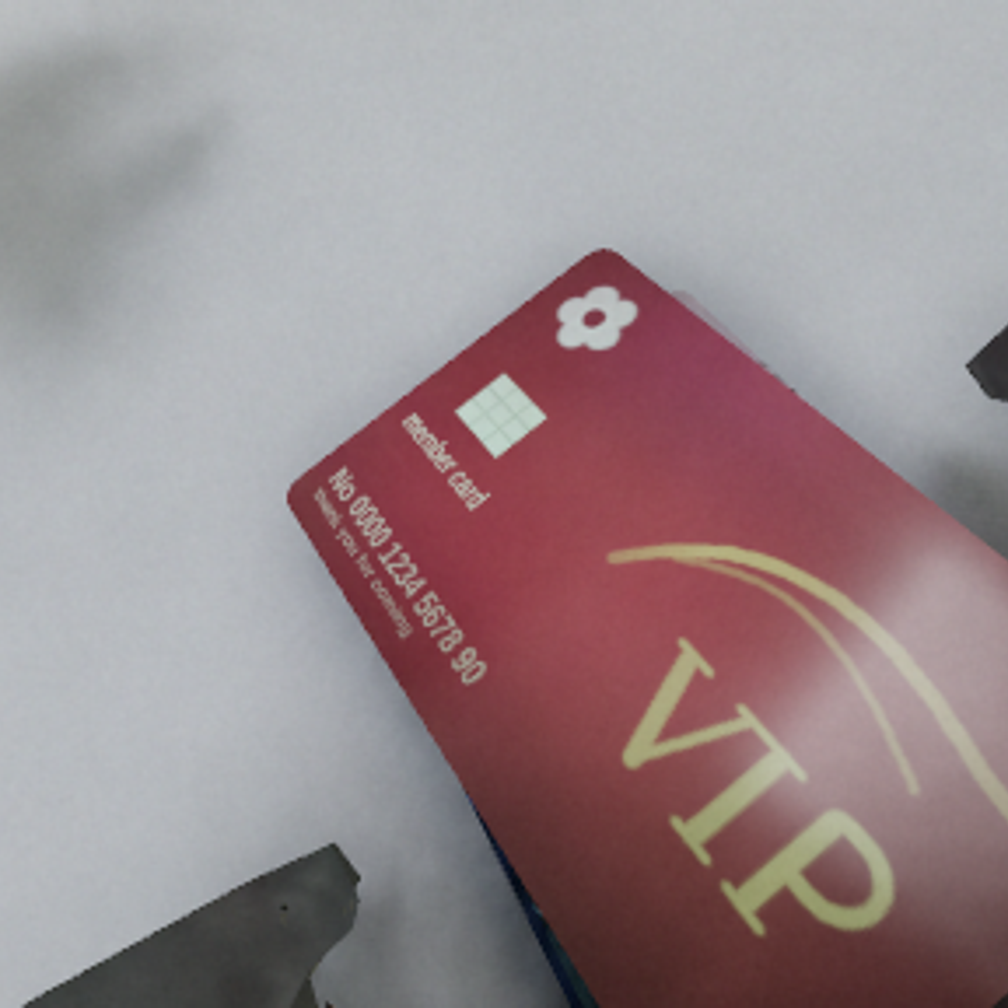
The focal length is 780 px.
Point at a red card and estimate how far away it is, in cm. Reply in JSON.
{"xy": [656, 610], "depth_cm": 8.0}
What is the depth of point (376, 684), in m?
0.10
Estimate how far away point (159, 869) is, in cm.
9.6
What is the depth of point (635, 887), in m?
0.07
